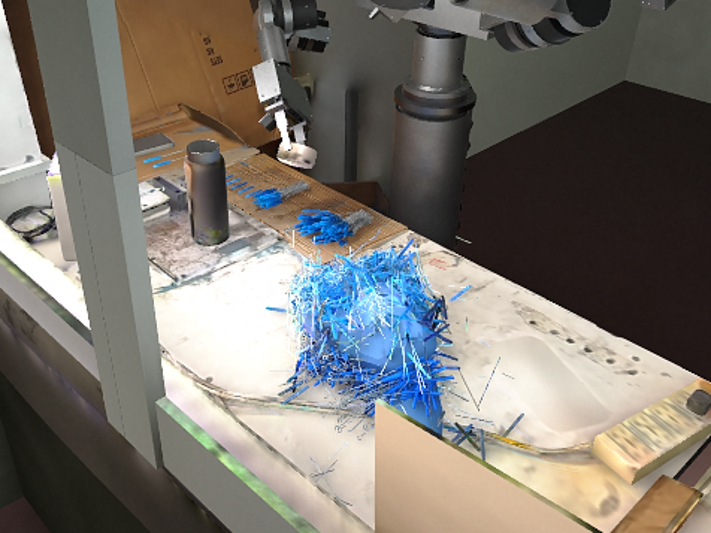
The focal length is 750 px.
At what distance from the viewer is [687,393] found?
1115 mm

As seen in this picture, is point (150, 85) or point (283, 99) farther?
point (150, 85)

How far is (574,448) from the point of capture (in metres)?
1.04

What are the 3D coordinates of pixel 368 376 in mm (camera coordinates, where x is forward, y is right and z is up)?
(1084, 18, -158)

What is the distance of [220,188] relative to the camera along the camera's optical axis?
1.36m

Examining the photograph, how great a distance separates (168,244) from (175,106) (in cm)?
63.3

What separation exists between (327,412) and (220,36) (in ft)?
4.29

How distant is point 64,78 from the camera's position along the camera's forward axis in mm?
543

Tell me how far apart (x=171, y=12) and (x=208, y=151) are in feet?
2.43

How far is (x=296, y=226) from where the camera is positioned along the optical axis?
4.805ft

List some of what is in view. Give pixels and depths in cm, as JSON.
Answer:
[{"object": "beige power strip", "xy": [631, 451], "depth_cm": 101.2}, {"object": "square base plate", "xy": [178, 259], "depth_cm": 138.4}]

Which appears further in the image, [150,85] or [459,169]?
[150,85]

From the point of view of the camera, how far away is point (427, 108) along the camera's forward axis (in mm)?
1489

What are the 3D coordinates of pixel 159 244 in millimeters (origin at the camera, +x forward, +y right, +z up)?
(1423, -376, 43)

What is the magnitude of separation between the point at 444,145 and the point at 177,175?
0.59m

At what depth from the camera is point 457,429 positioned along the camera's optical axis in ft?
3.48

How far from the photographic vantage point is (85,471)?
1310 mm
